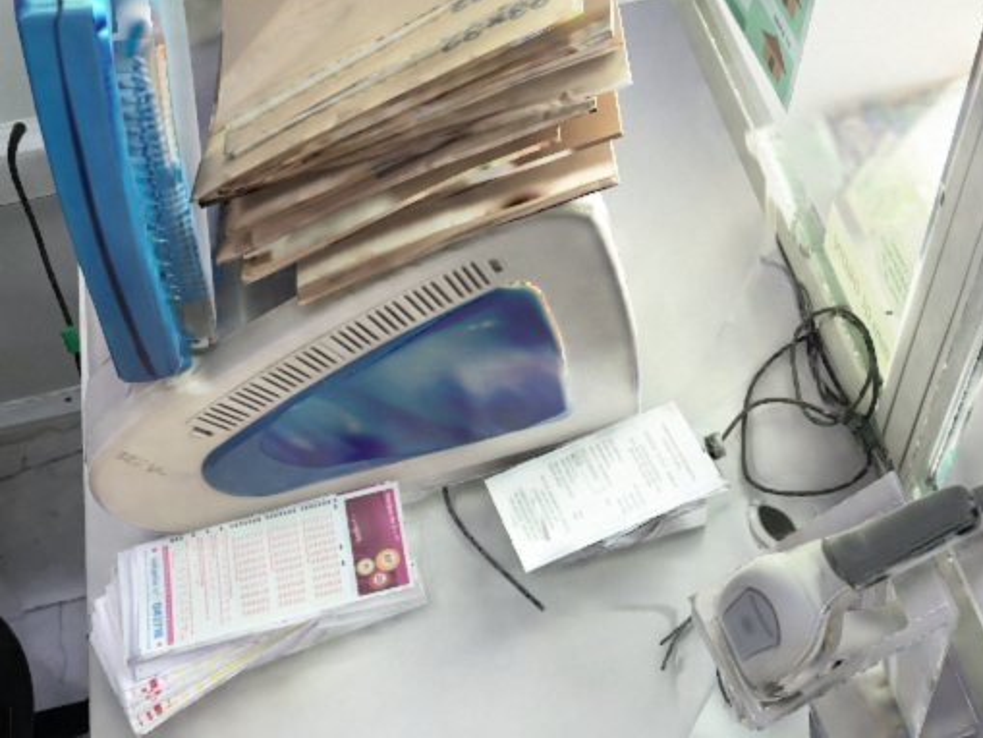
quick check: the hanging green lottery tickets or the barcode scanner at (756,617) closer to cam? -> The barcode scanner.
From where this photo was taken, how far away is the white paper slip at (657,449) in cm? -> 92cm.
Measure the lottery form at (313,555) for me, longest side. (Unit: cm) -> 19cm.
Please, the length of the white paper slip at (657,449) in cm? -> 15cm.
